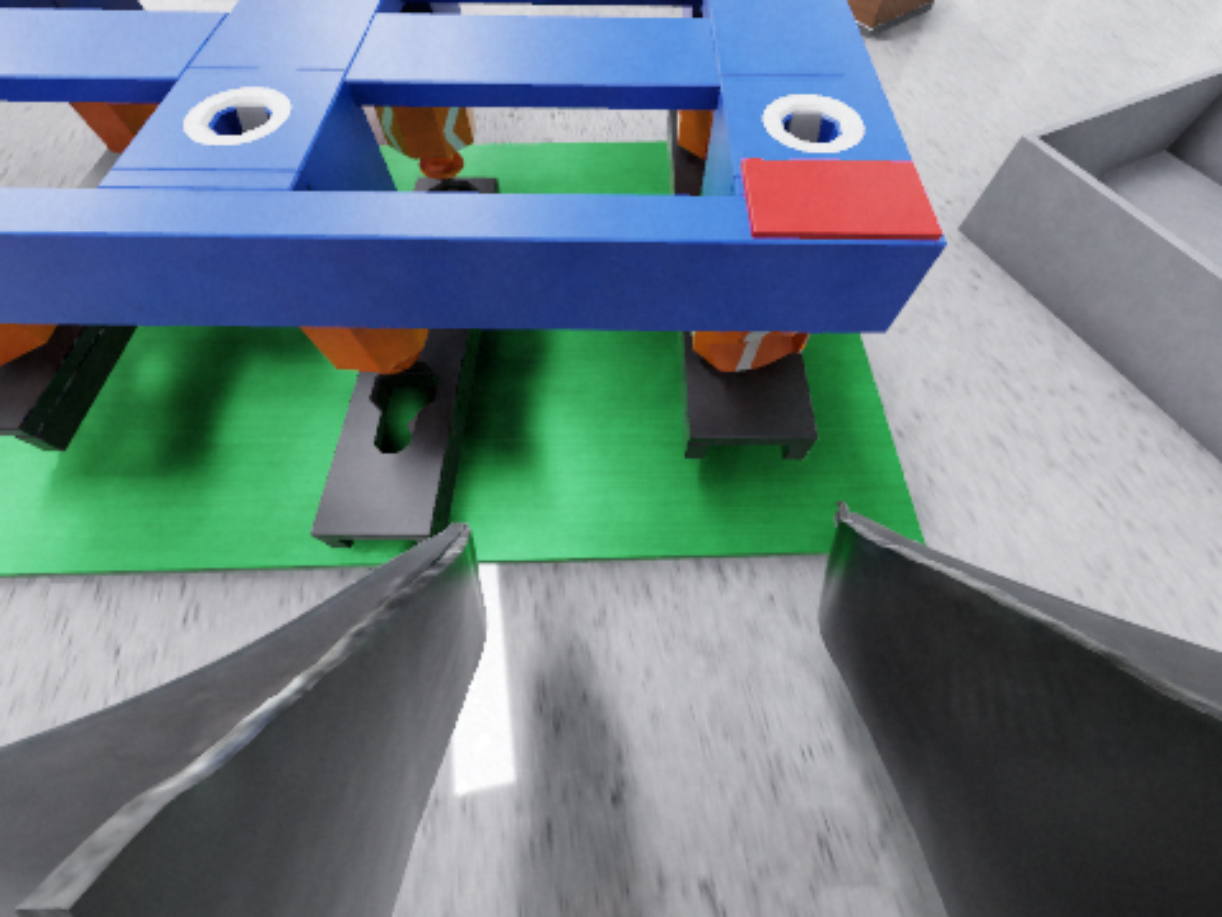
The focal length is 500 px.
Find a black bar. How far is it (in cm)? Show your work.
Location: (719, 411)
Opposite edges: (680, 394), (811, 397)
Size in the image = √((811 - 680)² + (397 - 394)²) = 131 px
Physical size ≈ 3.0 cm
Depth = focal length · physical size / size in the image = 500 · 3.0 / 131 = 11.5 cm
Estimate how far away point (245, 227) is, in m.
0.064
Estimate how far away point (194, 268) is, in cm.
6.8
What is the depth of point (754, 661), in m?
0.118
